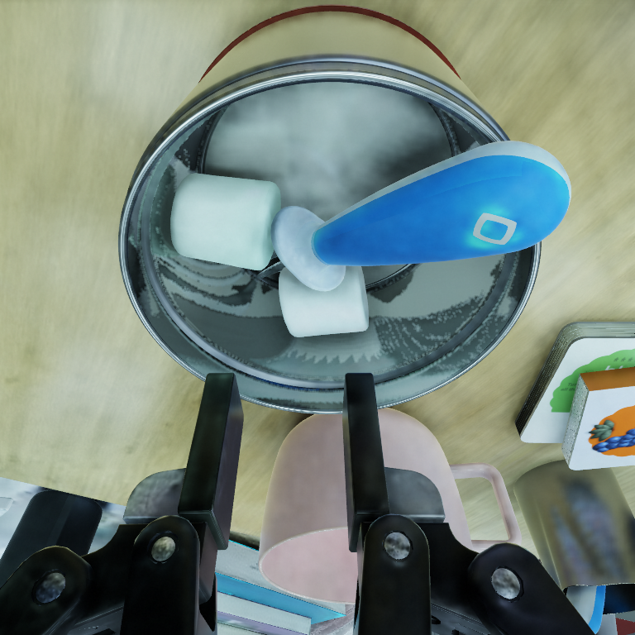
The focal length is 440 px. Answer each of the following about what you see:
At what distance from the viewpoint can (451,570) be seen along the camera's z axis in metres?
0.083

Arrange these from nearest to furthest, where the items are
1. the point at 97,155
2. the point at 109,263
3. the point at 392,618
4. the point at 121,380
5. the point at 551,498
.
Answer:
the point at 392,618 < the point at 97,155 < the point at 109,263 < the point at 121,380 < the point at 551,498

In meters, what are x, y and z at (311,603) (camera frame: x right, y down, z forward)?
(-0.008, 0.352, 0.547)

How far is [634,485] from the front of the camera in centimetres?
36.5

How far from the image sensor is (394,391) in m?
0.160

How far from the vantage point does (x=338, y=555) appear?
323 mm

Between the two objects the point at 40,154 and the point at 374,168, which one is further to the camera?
the point at 40,154

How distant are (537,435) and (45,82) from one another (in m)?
0.328

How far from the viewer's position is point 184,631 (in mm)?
72

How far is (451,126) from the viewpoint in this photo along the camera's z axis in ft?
0.491

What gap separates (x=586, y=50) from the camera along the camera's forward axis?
0.520ft

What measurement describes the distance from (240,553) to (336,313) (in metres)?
0.456

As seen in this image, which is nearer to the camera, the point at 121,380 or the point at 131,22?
the point at 131,22

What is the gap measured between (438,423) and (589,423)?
0.301 feet

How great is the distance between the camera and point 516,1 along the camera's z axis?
0.490ft

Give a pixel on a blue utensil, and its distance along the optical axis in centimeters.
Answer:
(481, 222), 8.9 centimeters

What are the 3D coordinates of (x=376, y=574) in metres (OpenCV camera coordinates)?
(0.010, 0.045, 0.078)

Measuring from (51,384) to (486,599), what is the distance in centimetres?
29.8
